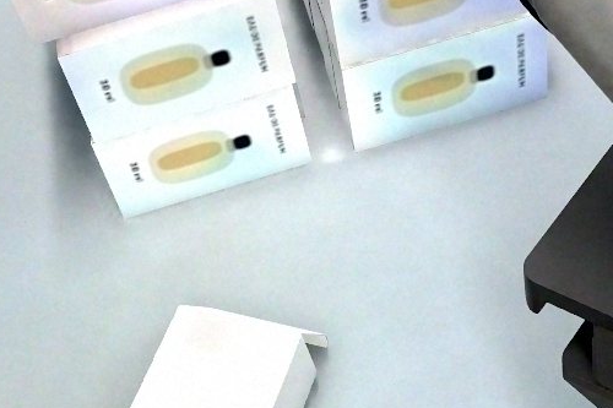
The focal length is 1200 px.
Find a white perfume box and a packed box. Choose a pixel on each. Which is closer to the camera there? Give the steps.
White perfume box: pixel (193, 386), depth ≈ 43.4 cm
Packed box: pixel (212, 39), depth ≈ 48.1 cm
Comparison: 43.4 < 48.1
Closer: white perfume box
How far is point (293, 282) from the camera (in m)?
0.496
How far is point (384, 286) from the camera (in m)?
0.484
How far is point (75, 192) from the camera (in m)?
0.564
